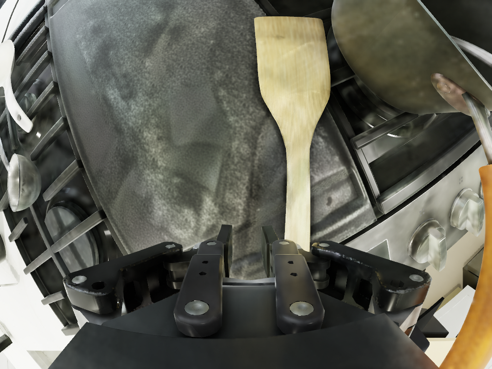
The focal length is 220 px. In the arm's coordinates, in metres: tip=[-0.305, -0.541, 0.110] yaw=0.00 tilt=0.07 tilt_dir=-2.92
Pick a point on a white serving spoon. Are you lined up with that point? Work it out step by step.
White serving spoon: at (26, 124)
Where the gripper would land: (250, 222)
Offset right in the image ≈ -0.286 m
Offset up in the image ≈ 0.109 m
Image right, in the arm's axes = (cos(yaw), sin(yaw)) = (cos(0.00), sin(0.00)) = (1.000, 0.000)
Image up, in the arm's axes = (-sin(yaw), cos(yaw)) = (0.000, 1.000)
Move = offset right × image right + offset up × image up = -0.286 × (1.000, 0.000) + 0.109 × (0.000, 1.000) = (-0.286, 0.109) m
New position = tip + move = (-0.305, -0.541) + (-0.286, 0.109) = (-0.591, -0.432) m
Distance to move = √((-0.286)² + 0.109²) = 0.306 m
Lined up (within 0.02 m)? 0.306 ≥ 0.02, so no
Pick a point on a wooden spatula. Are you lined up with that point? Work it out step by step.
Wooden spatula: at (298, 79)
Where the gripper would land: (250, 222)
Offset right in the image ≈ 0.037 m
Offset up in the image ≈ 0.118 m
Image right, in the arm's axes = (cos(yaw), sin(yaw)) = (cos(0.00), sin(0.00)) = (1.000, 0.000)
Image up, in the arm's axes = (-sin(yaw), cos(yaw)) = (0.000, 1.000)
Move = offset right × image right + offset up × image up = 0.037 × (1.000, 0.000) + 0.118 × (0.000, 1.000) = (0.037, 0.118) m
New position = tip + move = (-0.305, -0.541) + (0.037, 0.118) = (-0.268, -0.423) m
Distance to move = √(0.037² + 0.118²) = 0.124 m
Lined up (within 0.02 m)? 0.124 ≥ 0.02, so no
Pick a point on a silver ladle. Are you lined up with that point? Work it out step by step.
Silver ladle: at (26, 182)
Where the gripper would land: (250, 222)
Offset right in the image ≈ -0.237 m
Offset up in the image ≈ 0.038 m
Image right, in the arm's axes = (cos(yaw), sin(yaw)) = (cos(0.00), sin(0.00)) = (1.000, 0.000)
Image up, in the arm's axes = (-sin(yaw), cos(yaw)) = (0.000, 1.000)
Move = offset right × image right + offset up × image up = -0.237 × (1.000, 0.000) + 0.038 × (0.000, 1.000) = (-0.237, 0.038) m
New position = tip + move = (-0.305, -0.541) + (-0.237, 0.038) = (-0.542, -0.503) m
Distance to move = √((-0.237)² + 0.038²) = 0.240 m
Lined up (within 0.02 m)? 0.240 ≥ 0.02, so no
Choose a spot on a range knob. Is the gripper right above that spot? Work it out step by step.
Range knob: at (427, 243)
Where the gripper would land: (250, 222)
Offset right in the image ≈ 0.200 m
Offset up in the image ≈ -0.033 m
Image right, in the arm's axes = (cos(yaw), sin(yaw)) = (cos(0.00), sin(0.00)) = (1.000, 0.000)
Image up, in the arm's axes = (-sin(yaw), cos(yaw)) = (0.000, 1.000)
Move = offset right × image right + offset up × image up = 0.200 × (1.000, 0.000) + (-0.033) × (0.000, 1.000) = (0.200, -0.033) m
New position = tip + move = (-0.305, -0.541) + (0.200, -0.033) = (-0.105, -0.574) m
Distance to move = √(0.200² + (-0.033)²) = 0.203 m
Lined up (within 0.02 m)? 0.203 ≥ 0.02, so no
